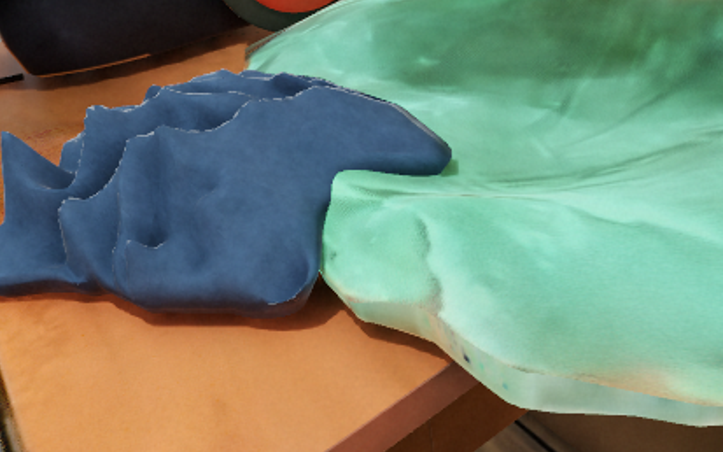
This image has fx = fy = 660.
Question: Need depth of the point at column 365, row 275 from the camera.
Answer: around 214mm

Question: What depth does the camera see the point at column 636, row 221 at?
Answer: around 221mm

Question: Could you estimate how much farther the point at column 540, row 135 is from the camera than the point at column 513, row 367?
Answer: around 109mm

Question: distance camera the blue cloth near column 142, row 211
Answer: around 237mm

